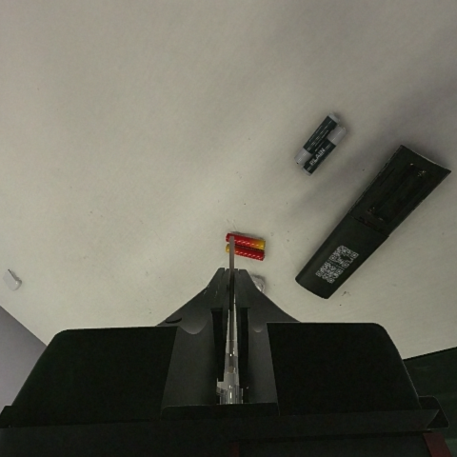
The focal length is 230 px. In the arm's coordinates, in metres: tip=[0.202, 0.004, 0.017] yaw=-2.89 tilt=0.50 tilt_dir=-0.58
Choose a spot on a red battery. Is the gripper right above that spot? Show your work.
Red battery: at (246, 242)
Spot straight below the gripper: (266, 213)
Error right in the picture ≈ -0.019 m
Error up in the picture ≈ -0.032 m
Picture right, in the arm's axes = (cos(yaw), sin(yaw)) = (cos(-2.89), sin(-2.89)) = (-0.969, -0.249)
Picture up, in the arm's axes = (-sin(yaw), cos(yaw)) = (0.249, -0.969)
Move = error right · picture right + error up · picture up = -0.019 · (-0.969, -0.249) + (-0.032) · (0.249, -0.969) = (0.010, 0.036) m
Goal = tip + move = (0.202, 0.004) + (0.010, 0.036) = (0.212, 0.040) m
Distance to move = √(0.010² + 0.036²) = 0.037 m
Lined up (within 0.02 m)? 0.037 ≥ 0.02, so no
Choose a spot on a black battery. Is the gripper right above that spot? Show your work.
Black battery: at (317, 161)
Spot straight below the gripper: (266, 213)
Error right in the picture ≈ 0.042 m
Error up in the picture ≈ 0.055 m
Picture right, in the arm's axes = (cos(yaw), sin(yaw)) = (cos(-2.89), sin(-2.89)) = (-0.969, -0.249)
Picture up, in the arm's axes = (-sin(yaw), cos(yaw)) = (0.249, -0.969)
Move = error right · picture right + error up · picture up = 0.042 · (-0.969, -0.249) + 0.055 · (0.249, -0.969) = (-0.027, -0.064) m
Goal = tip + move = (0.202, 0.004) + (-0.027, -0.064) = (0.175, -0.060) m
Distance to move = √((-0.027)² + (-0.064)²) = 0.069 m
Lined up (within 0.02 m)? 0.069 ≥ 0.02, so no
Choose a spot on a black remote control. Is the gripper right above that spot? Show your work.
Black remote control: at (397, 191)
Spot straight below the gripper: (266, 213)
Error right in the picture ≈ 0.107 m
Error up in the picture ≈ 0.035 m
Picture right, in the arm's axes = (cos(yaw), sin(yaw)) = (cos(-2.89), sin(-2.89)) = (-0.969, -0.249)
Picture up, in the arm's axes = (-sin(yaw), cos(yaw)) = (0.249, -0.969)
Move = error right · picture right + error up · picture up = 0.107 · (-0.969, -0.249) + 0.035 · (0.249, -0.969) = (-0.095, -0.061) m
Goal = tip + move = (0.202, 0.004) + (-0.095, -0.061) = (0.107, -0.057) m
Distance to move = √((-0.095)² + (-0.061)²) = 0.113 m
Lined up (within 0.02 m)? 0.113 ≥ 0.02, so no
